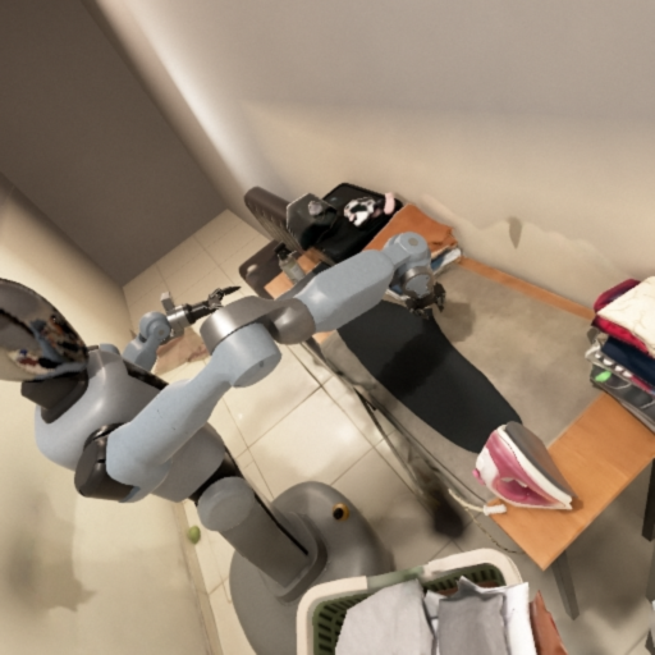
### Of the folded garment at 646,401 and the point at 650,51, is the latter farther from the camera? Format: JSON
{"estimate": false}

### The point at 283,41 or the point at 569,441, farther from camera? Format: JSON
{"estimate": "point at 283,41"}

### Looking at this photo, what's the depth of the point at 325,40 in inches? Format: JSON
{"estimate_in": 39.6}

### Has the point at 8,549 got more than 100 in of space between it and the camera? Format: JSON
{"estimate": false}

